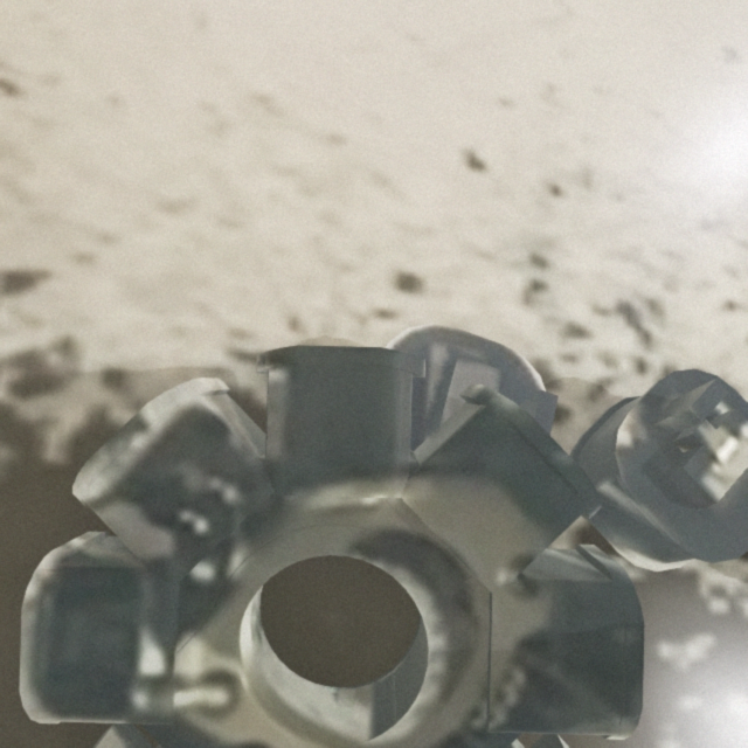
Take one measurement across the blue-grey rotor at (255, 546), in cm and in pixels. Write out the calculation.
True size ≈ 7.6 cm
Edges: (59, 546), (595, 546)
Apparent size = 595 - 59 = 536 px
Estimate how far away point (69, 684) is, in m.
0.105
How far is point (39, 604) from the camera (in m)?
0.104
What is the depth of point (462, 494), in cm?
10.5
